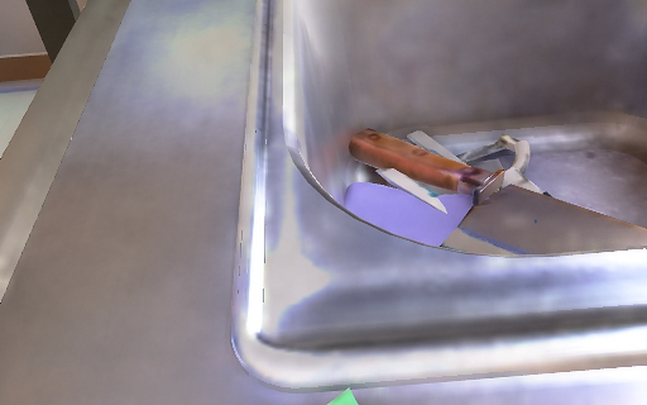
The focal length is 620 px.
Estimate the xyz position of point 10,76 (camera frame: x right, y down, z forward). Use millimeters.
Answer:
(-958, -385, 1904)

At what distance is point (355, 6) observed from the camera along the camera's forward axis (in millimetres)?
420

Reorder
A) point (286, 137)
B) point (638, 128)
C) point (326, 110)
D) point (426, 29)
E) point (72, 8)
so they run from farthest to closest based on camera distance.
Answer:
point (72, 8)
point (638, 128)
point (426, 29)
point (326, 110)
point (286, 137)

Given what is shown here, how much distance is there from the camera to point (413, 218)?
39.8 centimetres

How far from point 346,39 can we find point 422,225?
0.138 meters

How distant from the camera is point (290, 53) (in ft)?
0.922

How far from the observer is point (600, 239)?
370 mm

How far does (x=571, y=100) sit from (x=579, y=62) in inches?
1.21

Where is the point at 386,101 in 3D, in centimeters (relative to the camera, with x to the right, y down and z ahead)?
(4.7, -7.6, 46.9)

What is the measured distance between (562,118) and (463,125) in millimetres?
77

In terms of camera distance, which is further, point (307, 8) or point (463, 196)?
point (463, 196)

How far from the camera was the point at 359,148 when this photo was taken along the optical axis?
45.3 cm

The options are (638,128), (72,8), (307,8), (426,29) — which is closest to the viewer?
(307,8)

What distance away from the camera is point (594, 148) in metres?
0.471

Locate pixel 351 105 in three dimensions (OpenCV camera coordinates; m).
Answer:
(0.021, -0.070, 0.450)

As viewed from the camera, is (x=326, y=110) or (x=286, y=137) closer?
(x=286, y=137)

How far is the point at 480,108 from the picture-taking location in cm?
47.8

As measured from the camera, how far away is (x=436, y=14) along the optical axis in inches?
17.14

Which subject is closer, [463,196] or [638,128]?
[463,196]

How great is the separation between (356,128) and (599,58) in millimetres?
186

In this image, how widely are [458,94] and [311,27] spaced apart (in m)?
0.142

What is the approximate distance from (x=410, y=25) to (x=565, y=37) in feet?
0.374

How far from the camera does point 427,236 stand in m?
0.386
